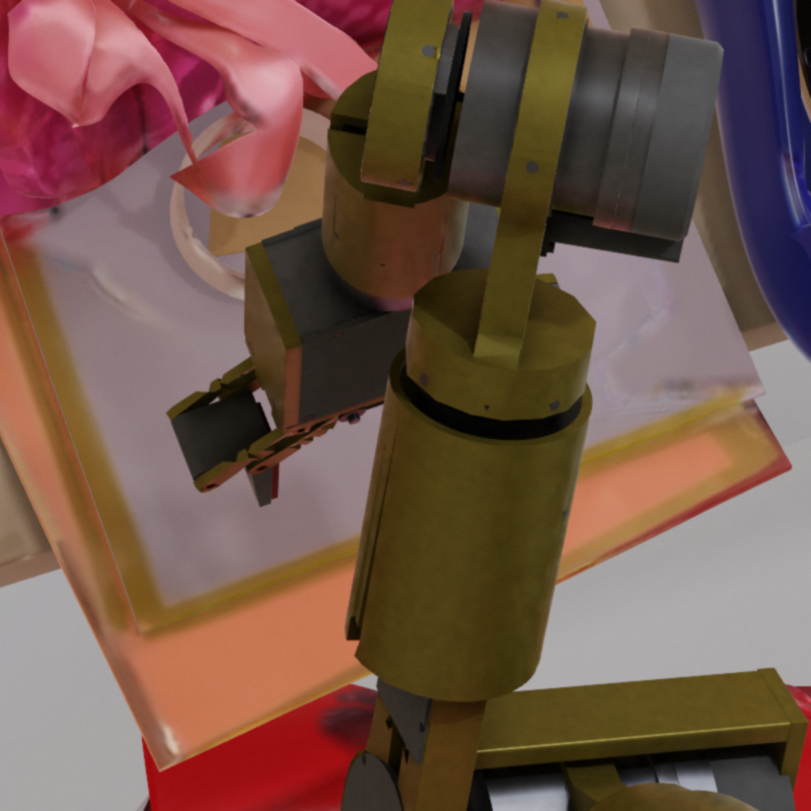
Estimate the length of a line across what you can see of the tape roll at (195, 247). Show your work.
Real span ≈ 4.9 cm
Edge pixels: (170, 203), (237, 297)
Apparent span = √((237 − 170)² + (297 − 203)²) = 115 px
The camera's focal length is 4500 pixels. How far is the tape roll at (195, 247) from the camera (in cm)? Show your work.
Distance from the camera = focal length × real span ÷ apparent span = 4500 × 4.9 ÷ 115 = 191.7 cm
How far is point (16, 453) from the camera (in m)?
1.871
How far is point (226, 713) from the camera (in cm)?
183.6
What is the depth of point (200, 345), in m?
1.882
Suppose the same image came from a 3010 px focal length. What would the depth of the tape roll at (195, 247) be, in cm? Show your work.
Distance from the camera = focal length × real span ÷ apparent span = 3010 × 4.9 ÷ 115 = 128.3 cm
